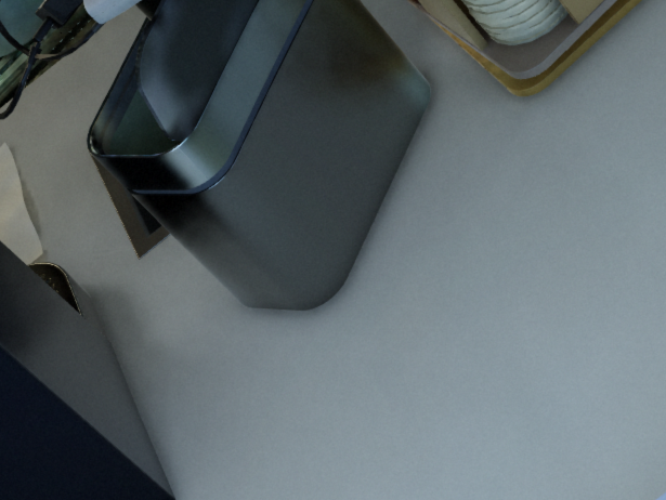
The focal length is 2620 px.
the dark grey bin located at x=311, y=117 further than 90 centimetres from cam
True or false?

true

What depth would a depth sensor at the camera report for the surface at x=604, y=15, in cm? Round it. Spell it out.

two hundred twelve centimetres

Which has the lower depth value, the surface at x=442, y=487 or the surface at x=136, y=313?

the surface at x=442, y=487

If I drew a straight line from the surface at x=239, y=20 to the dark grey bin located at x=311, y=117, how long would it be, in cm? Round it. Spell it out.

eleven centimetres

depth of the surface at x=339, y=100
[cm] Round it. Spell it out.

two hundred eleven centimetres

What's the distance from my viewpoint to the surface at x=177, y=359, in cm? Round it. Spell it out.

two hundred nineteen centimetres

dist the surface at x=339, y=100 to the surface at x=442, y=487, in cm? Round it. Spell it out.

thirty-five centimetres

